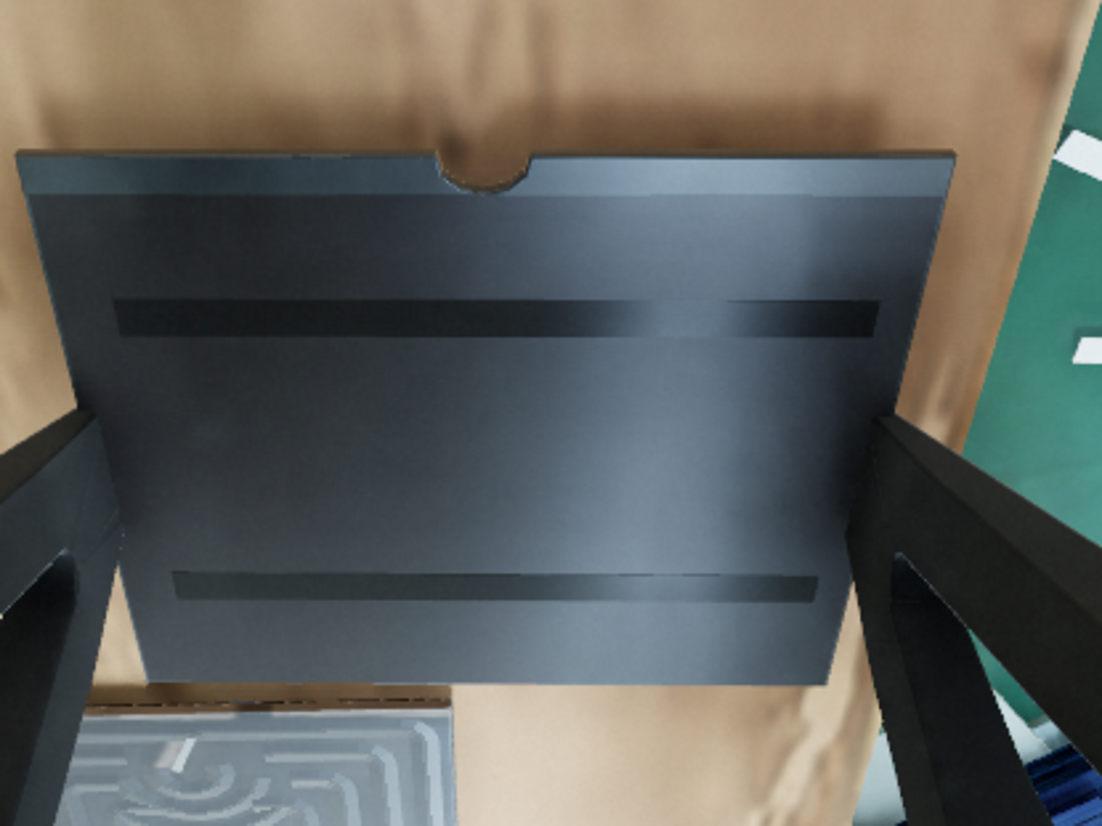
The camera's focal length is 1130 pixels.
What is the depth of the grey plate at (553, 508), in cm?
11.1
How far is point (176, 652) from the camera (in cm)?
12.9
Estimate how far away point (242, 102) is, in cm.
10.8
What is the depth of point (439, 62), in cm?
10.5
